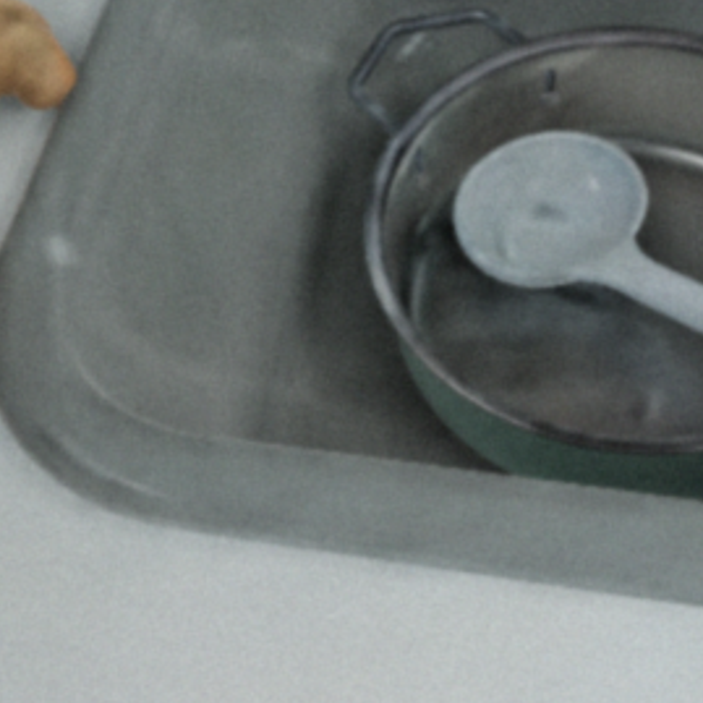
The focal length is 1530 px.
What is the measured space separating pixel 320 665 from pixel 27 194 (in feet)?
0.30

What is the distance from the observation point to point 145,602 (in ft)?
0.68

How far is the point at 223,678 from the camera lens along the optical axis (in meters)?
0.20

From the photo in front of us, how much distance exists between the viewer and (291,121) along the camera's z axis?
310 millimetres

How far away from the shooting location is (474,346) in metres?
0.30

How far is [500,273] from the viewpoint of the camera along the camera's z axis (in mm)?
293

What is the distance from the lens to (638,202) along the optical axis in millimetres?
303

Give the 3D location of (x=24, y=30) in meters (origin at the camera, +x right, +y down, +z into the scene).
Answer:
(-0.055, -0.054, 0.251)

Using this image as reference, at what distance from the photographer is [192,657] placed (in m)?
0.20

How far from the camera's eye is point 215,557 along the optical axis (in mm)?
210

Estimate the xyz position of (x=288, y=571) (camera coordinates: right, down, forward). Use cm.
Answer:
(-0.8, 2.9, 20.8)

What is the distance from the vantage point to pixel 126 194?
25.2cm

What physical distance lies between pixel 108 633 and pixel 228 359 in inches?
3.31

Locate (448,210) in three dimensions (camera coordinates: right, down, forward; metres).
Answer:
(0.020, -0.030, 0.319)
